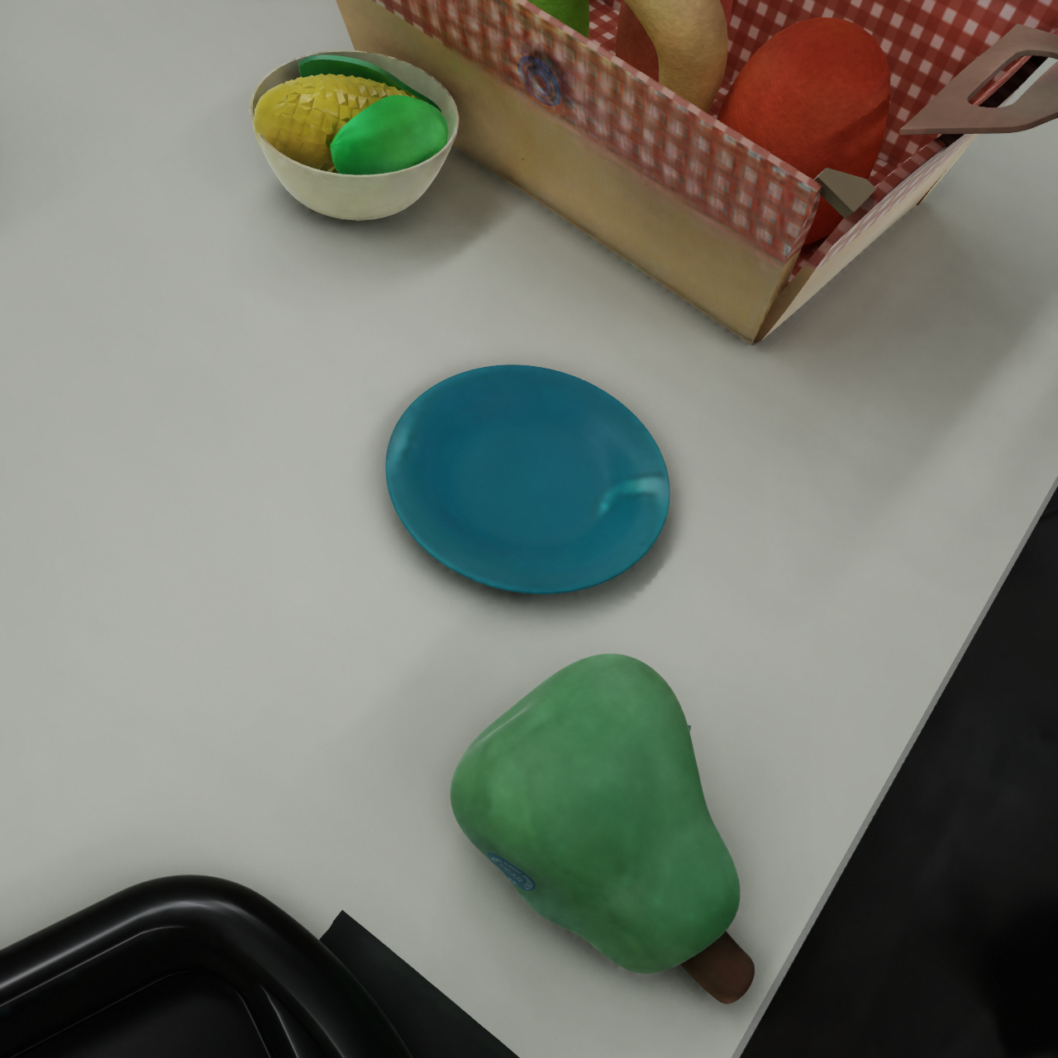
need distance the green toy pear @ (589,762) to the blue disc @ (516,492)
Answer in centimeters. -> 13.7
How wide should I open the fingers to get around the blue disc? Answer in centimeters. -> 9.8
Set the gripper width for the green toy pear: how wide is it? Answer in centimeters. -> 5.3
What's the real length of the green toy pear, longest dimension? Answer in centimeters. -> 9.5
